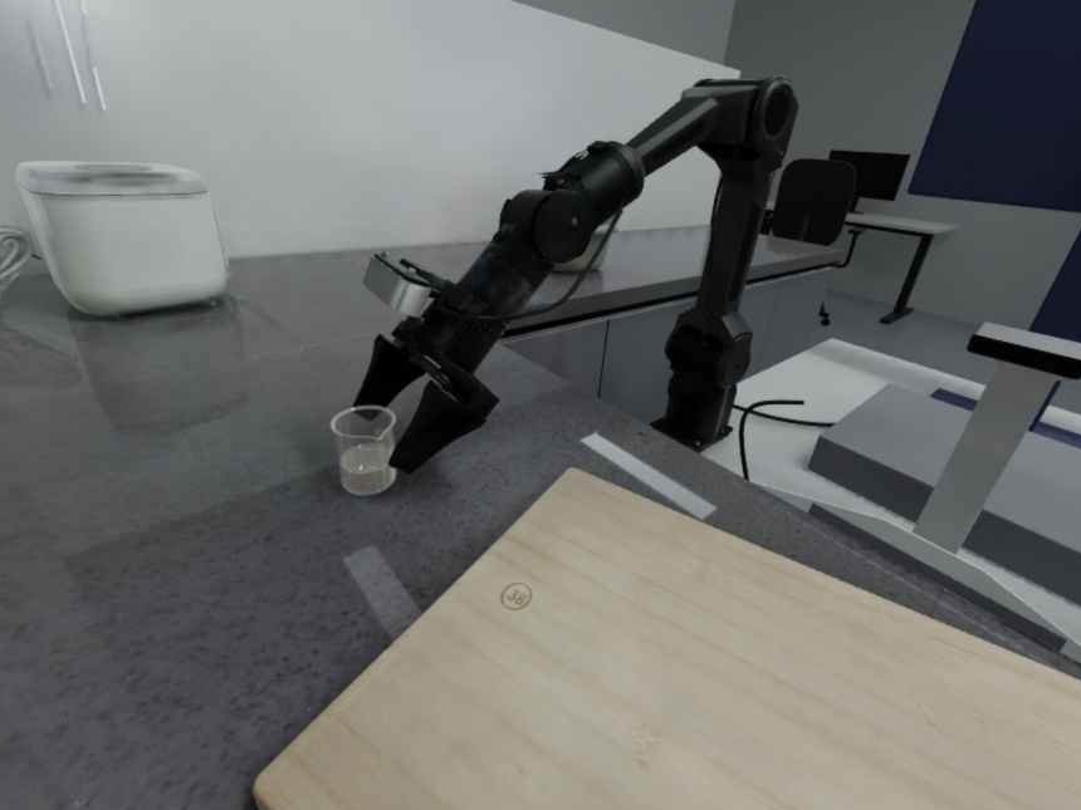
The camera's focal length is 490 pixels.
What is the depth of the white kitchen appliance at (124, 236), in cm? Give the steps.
Physical size ≈ 22.5 cm
Endpoints: (113, 162), (137, 315)
Size in the image = sqrt((137 - 113)^2 + (315 - 162)^2) = 155 px
Depth = focal length * physical size / size in the image = 490 * 22.5 / 155 = 71.1 cm
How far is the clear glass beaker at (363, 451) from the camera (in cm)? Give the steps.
Physical size ≈ 7.2 cm
Endpoints: (362, 405), (364, 494)
Size in the image = sqrt((364 - 362)^2 + (494 - 405)^2) = 89 px
Depth = focal length * physical size / size in the image = 490 * 7.2 / 89 = 39.6 cm
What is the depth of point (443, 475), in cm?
42.6
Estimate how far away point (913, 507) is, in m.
0.560
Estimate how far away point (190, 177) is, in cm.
69.5
